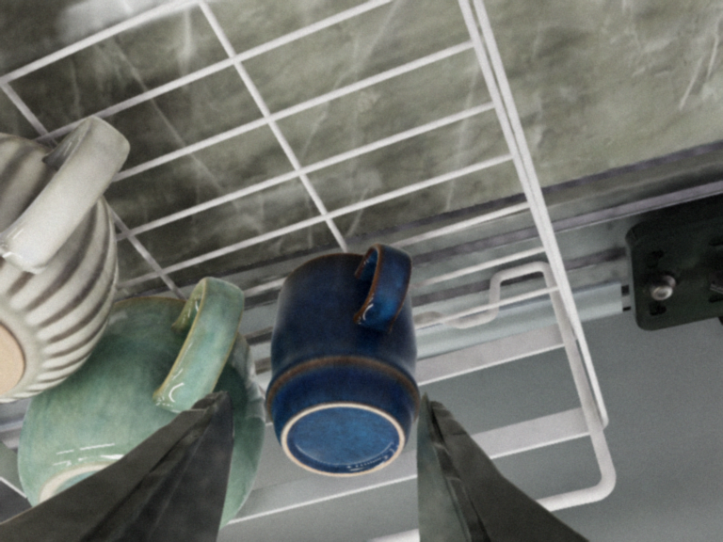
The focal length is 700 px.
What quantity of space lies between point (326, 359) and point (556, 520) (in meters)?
0.19

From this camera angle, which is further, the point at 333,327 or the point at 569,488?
the point at 569,488

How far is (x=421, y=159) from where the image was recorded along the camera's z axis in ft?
1.13

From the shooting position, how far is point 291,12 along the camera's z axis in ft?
0.97

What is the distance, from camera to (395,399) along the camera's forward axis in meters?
0.27

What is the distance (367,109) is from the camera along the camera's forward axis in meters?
0.33

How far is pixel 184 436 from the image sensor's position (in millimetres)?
114

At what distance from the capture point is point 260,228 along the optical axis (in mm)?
369

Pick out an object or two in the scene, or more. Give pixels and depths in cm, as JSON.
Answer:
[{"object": "small dark blue cup", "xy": [348, 335], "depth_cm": 28.1}, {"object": "white wire dish rack", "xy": [565, 426], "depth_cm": 31.0}]

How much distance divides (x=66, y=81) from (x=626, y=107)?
0.838ft

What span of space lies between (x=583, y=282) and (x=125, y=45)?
0.27m

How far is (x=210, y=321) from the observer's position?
27.7 centimetres

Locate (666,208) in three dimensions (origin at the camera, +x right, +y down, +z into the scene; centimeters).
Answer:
(15.9, -3.3, 36.6)

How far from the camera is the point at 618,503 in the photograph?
56.0 centimetres

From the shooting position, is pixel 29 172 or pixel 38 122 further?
pixel 38 122

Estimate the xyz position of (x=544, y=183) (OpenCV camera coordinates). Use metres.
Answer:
(0.092, -0.044, 0.354)

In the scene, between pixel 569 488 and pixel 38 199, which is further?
pixel 569 488

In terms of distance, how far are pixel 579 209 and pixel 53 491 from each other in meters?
0.28
